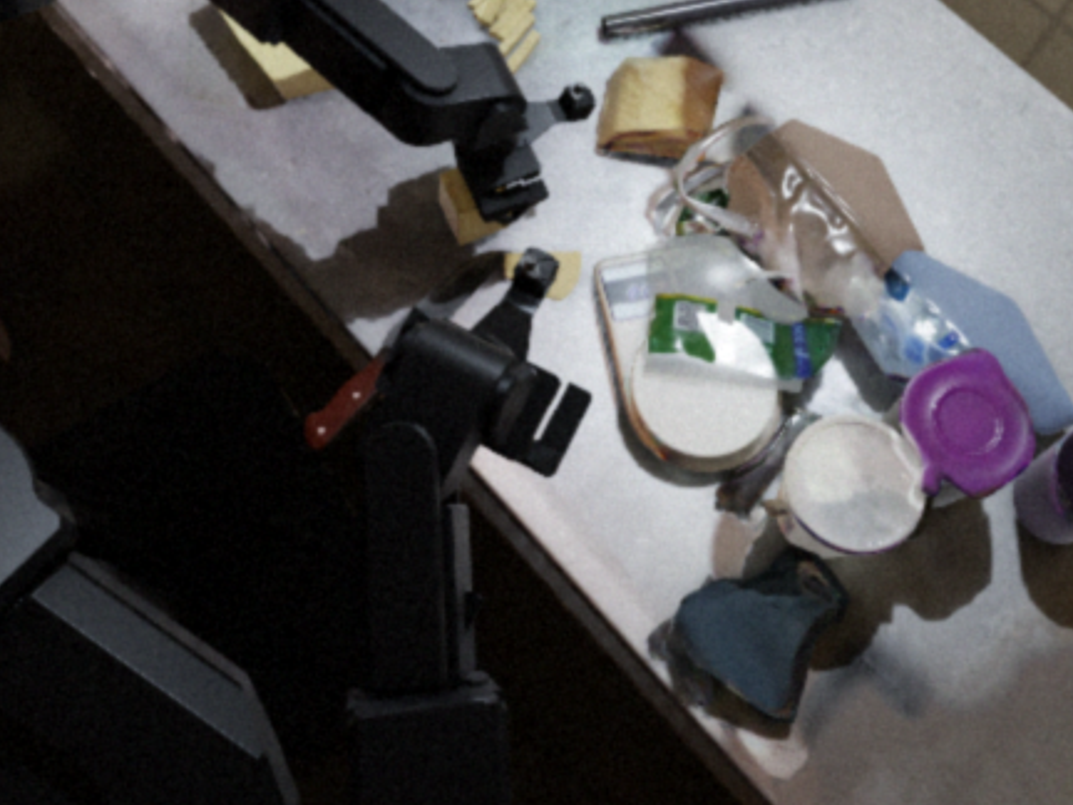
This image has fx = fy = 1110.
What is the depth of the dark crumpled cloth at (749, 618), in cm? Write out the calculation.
Real span ~ 15.5 cm
Opposite edges: (708, 705), (785, 546)
Apparent span = sqrt((785 - 708)**2 + (705 - 546)**2) = 177 px
Depth = focal length * real span / apparent span = 1110 * 15.5 / 177 = 97.2 cm
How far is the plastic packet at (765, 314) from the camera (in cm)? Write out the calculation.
Real span ~ 19.2 cm
Opposite edges: (648, 298), (841, 325)
Apparent span = sqrt((841 - 648)**2 + (325 - 298)**2) = 195 px
Depth = focal length * real span / apparent span = 1110 * 19.2 / 195 = 109.3 cm
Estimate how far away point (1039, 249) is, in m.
1.188
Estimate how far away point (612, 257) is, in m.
1.128
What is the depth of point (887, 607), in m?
1.023
